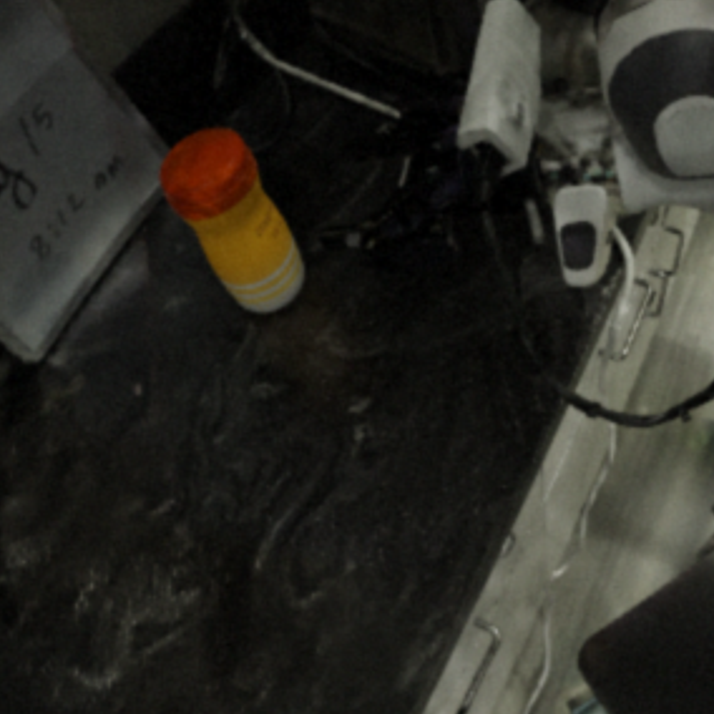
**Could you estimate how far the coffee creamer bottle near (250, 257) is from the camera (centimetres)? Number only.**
56.5

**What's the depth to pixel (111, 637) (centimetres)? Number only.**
52.1

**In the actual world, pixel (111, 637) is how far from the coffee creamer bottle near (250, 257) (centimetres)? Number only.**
33.2

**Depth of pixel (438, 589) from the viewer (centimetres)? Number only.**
47.6

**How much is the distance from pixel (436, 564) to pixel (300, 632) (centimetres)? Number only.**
11.4

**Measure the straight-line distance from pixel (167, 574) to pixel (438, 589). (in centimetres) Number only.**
22.3

